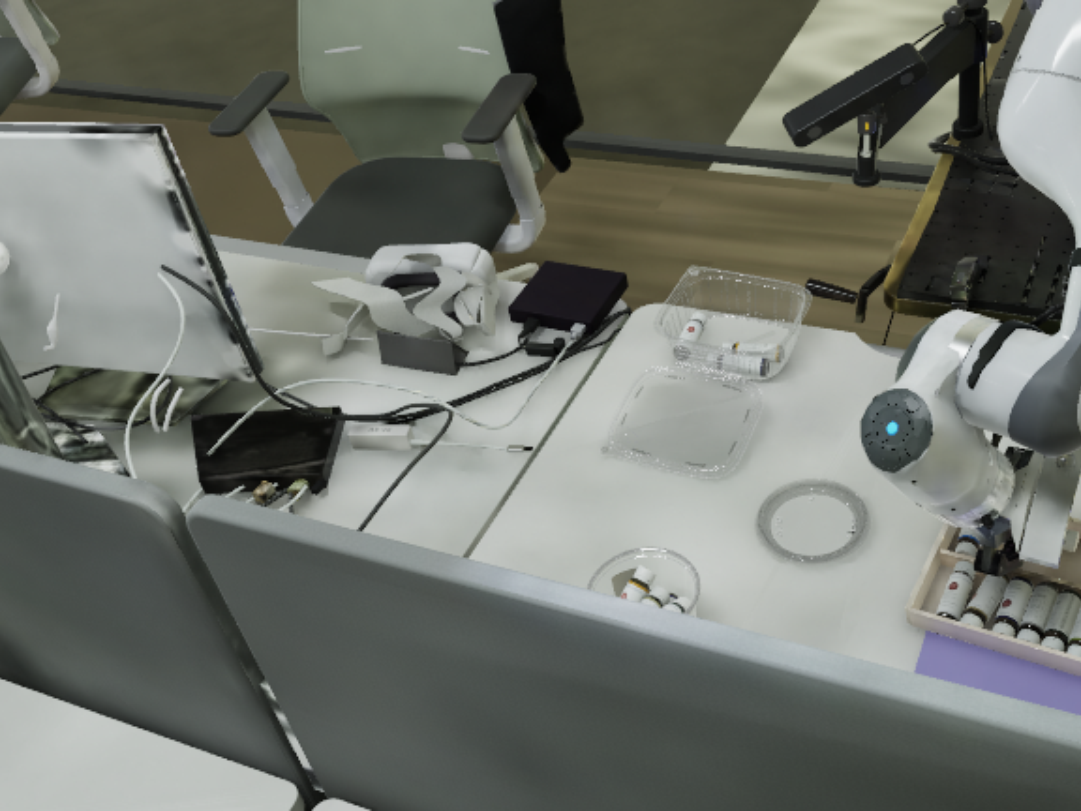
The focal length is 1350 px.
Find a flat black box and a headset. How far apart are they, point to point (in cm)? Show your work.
Flat black box: at (595, 295), depth: about 185.9 cm
Headset: at (426, 299), depth: about 182.3 cm
Difference in the image plane: about 22.9 cm
Depth difference = 185.9 - 182.3 = 3.6 cm
Distance = sqrt(difference in the image plane^2 + depth difference^2) = sqrt(22.9^2 + 3.6^2) = 23.2 cm
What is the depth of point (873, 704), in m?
0.862
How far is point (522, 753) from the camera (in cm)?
111.4
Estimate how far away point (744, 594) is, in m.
1.452
